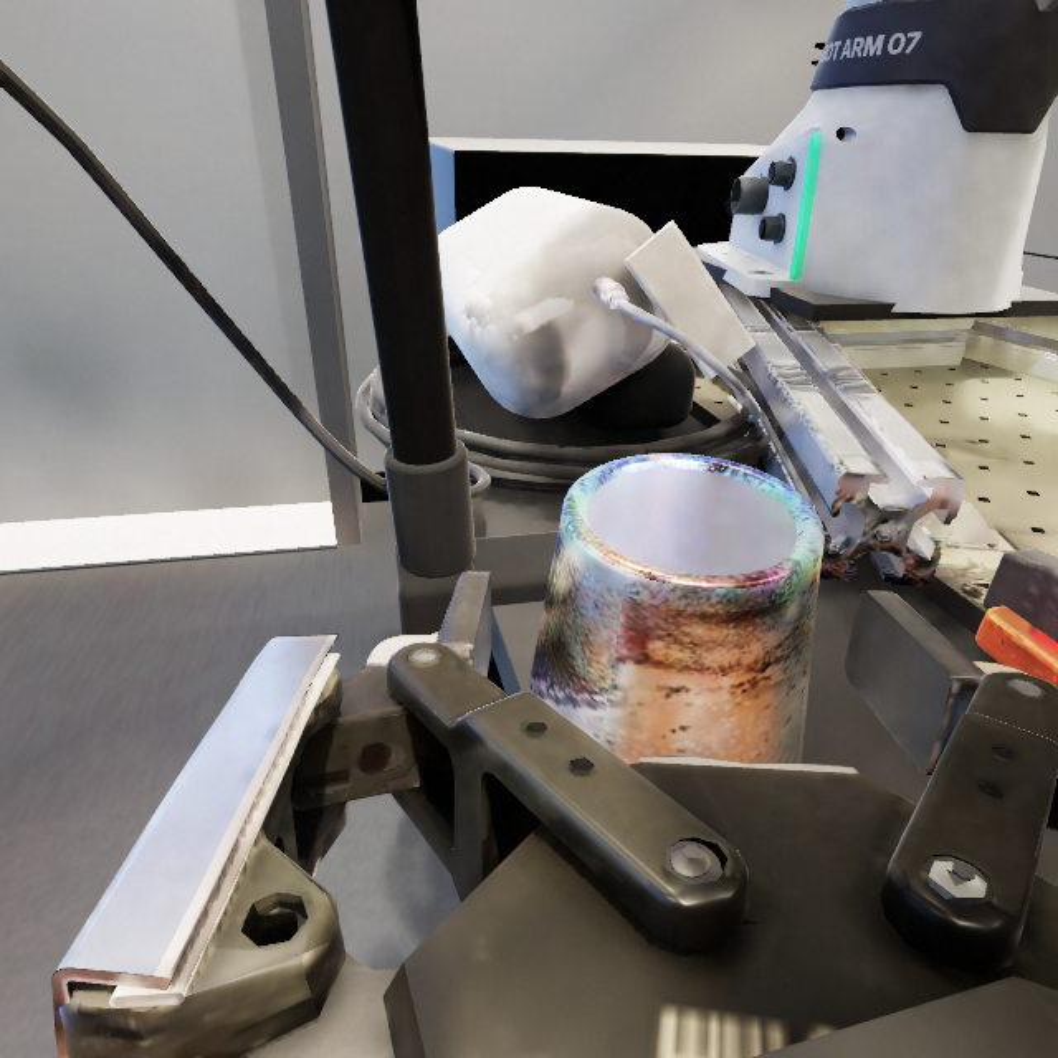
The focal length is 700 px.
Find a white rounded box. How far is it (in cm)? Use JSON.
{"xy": [572, 344], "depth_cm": 28.8}
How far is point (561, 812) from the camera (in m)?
0.077
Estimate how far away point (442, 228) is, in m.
0.691
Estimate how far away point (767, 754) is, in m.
0.138
